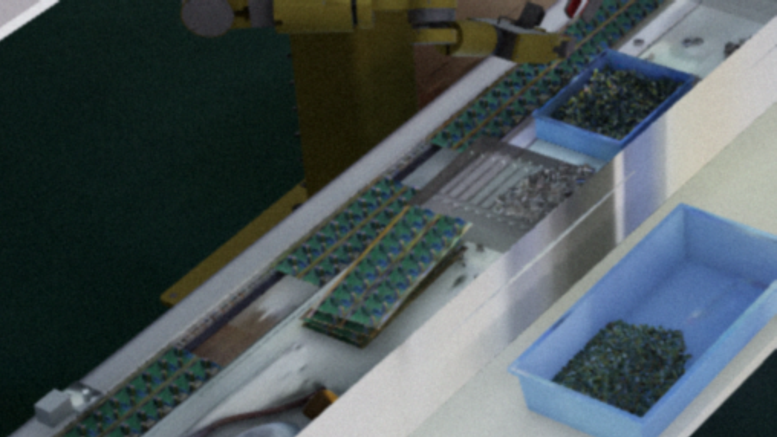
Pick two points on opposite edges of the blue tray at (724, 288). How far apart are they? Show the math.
Physical size ≈ 20.5 cm
Edges: (605, 275), (711, 381)
Size in the image = sqrt((711 - 605)^2 + (381 - 275)^2) = 150 px
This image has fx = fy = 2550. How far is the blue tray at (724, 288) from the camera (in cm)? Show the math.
Depth = focal length * physical size / size in the image = 2550 * 20.5 / 150 = 348.5 cm
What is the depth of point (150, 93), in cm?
513.4
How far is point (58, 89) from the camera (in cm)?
518.1
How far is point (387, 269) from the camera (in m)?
3.281
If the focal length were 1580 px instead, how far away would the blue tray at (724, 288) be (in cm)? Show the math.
Depth = focal length * physical size / size in the image = 1580 * 20.5 / 150 = 215.9 cm
